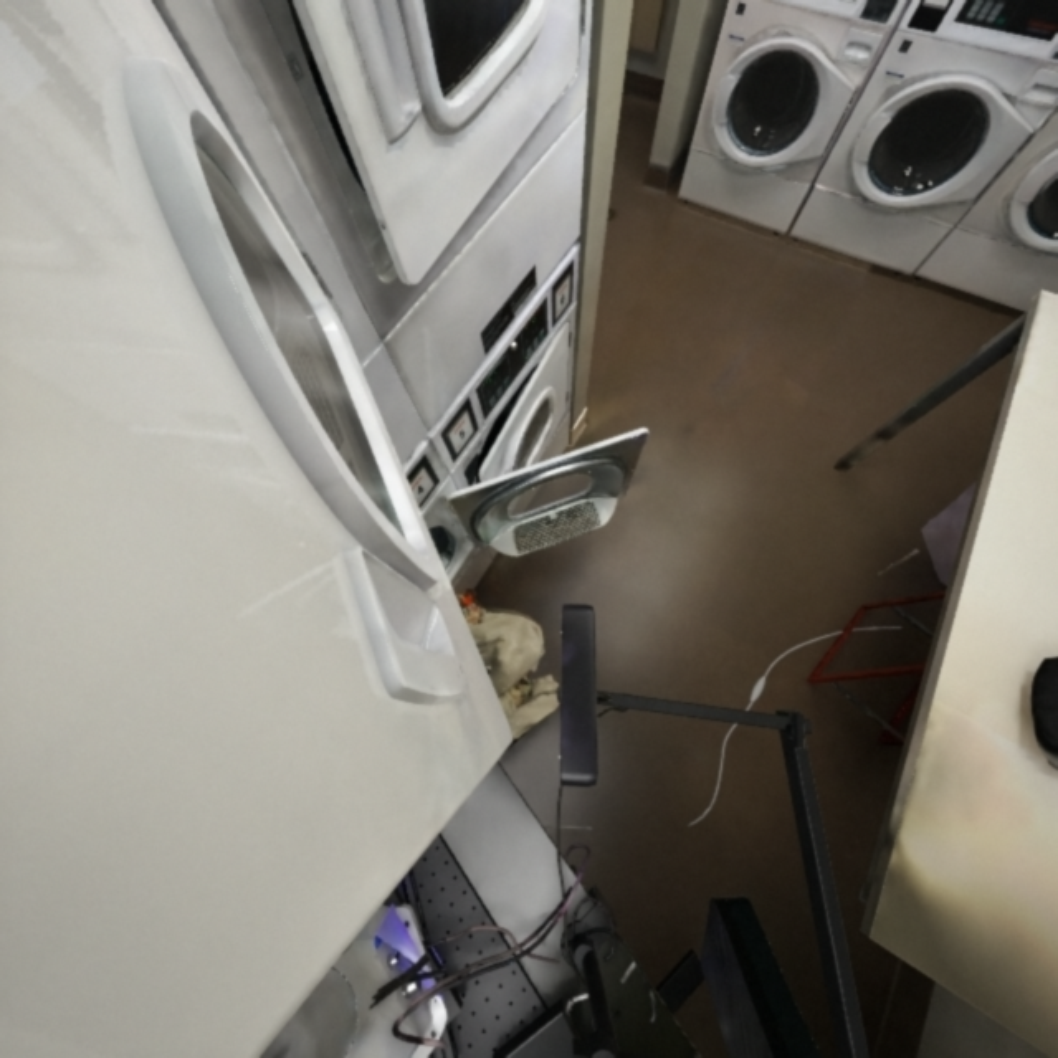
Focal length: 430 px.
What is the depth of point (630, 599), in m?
1.92
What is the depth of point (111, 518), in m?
0.07
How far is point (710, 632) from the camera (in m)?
1.85
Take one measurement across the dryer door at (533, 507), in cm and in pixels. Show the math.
Physical size ≈ 58.4 cm
Endpoints: (466, 531), (634, 473)
Apparent size = √((634 − 466)² + (531 − 473)²) = 178 px
